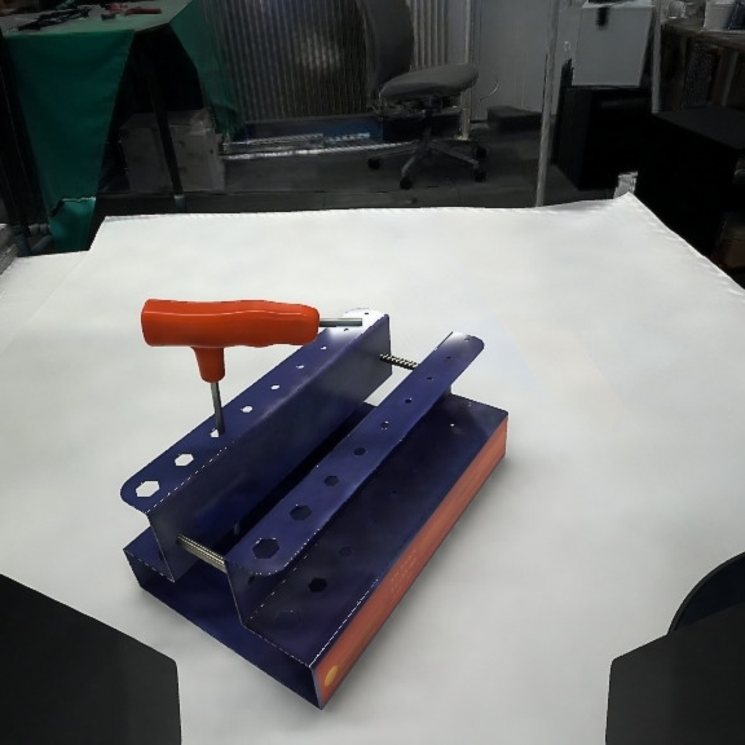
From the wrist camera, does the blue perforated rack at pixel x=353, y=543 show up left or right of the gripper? left
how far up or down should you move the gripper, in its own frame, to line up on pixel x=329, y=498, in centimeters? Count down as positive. 5.0
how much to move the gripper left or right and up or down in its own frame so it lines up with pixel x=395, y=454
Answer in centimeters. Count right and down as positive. [0.8, 5.8]
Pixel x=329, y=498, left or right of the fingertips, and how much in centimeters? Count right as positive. -2.2
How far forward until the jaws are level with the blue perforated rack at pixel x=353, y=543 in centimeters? 22.3
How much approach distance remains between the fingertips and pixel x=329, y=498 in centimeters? 19.1
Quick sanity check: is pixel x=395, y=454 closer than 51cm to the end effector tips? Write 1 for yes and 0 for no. 1
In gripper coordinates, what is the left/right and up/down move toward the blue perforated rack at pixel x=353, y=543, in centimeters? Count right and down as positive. [-1.3, 8.6]
